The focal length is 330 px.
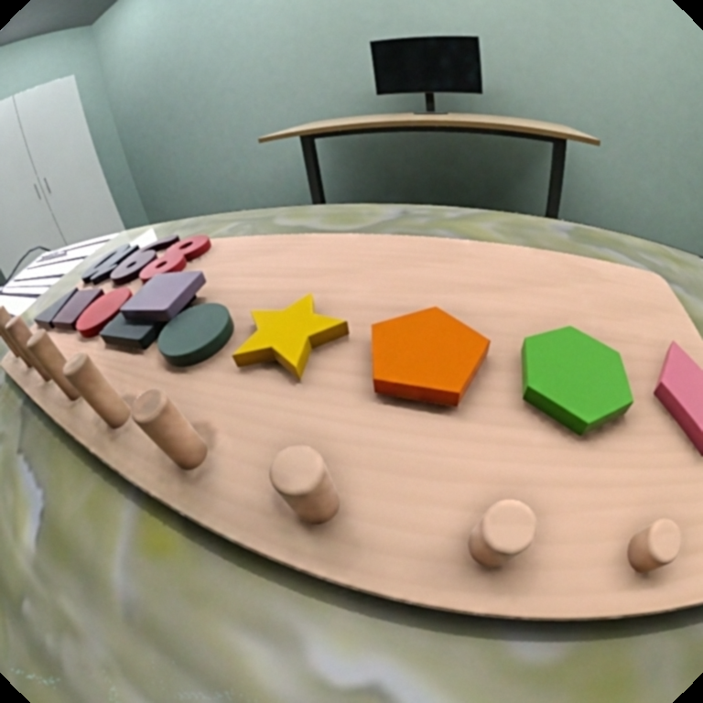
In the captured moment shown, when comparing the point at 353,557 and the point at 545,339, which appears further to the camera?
the point at 545,339

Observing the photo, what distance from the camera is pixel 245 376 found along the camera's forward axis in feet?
0.324

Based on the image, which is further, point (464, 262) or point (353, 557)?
point (464, 262)

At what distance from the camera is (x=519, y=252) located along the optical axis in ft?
0.444

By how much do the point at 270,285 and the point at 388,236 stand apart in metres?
0.065

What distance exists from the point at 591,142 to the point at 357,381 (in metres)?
1.530

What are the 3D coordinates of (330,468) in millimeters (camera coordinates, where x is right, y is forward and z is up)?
(-5, 73, -27)

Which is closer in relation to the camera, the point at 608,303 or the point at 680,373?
the point at 680,373

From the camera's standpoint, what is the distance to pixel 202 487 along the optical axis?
0.236 feet

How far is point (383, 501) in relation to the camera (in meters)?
0.066

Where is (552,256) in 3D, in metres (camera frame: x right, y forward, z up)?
(0.095, 0.130, 0.045)

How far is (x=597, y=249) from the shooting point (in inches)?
6.01

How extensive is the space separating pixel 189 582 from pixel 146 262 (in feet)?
0.613

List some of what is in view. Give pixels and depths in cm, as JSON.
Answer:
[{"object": "dark green disc", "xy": [210, 334], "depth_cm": 10.7}, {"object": "yellow star", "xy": [304, 329], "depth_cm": 10.2}, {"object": "green hexagon", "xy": [562, 368], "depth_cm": 7.6}, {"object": "light purple square", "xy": [145, 304], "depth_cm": 12.1}, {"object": "orange pentagon", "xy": [403, 362], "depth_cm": 8.6}]

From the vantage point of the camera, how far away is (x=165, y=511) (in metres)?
0.077

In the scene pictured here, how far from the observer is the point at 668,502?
47 millimetres

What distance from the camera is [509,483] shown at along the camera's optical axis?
63mm

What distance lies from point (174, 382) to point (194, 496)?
0.151 feet
